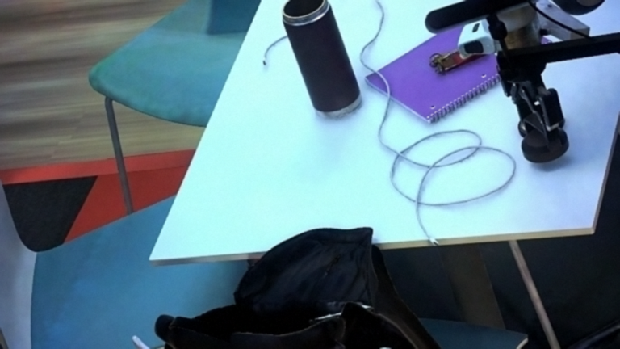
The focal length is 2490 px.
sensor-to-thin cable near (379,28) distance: 14.6 ft
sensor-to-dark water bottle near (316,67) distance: 13.8 ft
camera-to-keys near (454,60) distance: 14.0 ft
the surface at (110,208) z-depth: 18.5 ft
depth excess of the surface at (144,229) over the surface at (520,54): 3.5 ft
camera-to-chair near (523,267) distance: 15.1 ft
